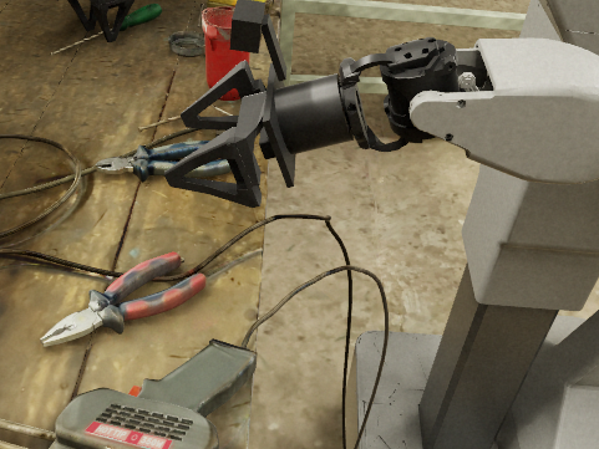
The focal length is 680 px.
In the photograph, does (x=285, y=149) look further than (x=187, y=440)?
Yes

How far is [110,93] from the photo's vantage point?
95.8 cm

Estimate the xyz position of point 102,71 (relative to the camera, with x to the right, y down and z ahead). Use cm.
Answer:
(-28.9, -22.4, 100.4)

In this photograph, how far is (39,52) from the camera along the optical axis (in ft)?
3.38

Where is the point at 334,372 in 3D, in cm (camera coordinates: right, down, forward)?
(8.8, 37.5, 169.5)

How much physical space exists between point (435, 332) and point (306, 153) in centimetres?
88.5

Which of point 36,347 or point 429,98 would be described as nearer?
point 429,98

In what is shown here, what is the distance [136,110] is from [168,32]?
0.24 metres

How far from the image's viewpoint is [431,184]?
2.34m

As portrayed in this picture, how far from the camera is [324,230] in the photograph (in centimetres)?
211.1

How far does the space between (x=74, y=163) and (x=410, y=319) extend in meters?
1.23

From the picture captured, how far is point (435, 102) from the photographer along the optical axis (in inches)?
20.27

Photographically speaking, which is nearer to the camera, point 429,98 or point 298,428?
point 429,98

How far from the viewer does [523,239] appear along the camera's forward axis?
33.89 inches

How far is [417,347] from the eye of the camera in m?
1.47

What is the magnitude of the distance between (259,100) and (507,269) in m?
0.50

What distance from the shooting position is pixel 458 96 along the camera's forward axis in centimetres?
51.5

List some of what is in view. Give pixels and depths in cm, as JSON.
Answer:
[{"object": "grey ring", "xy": [173, 37], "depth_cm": 107.6}, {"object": "soldering gun cord", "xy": [379, 374], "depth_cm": 90.8}, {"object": "grey soldering gun", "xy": [156, 438], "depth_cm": 49.6}]
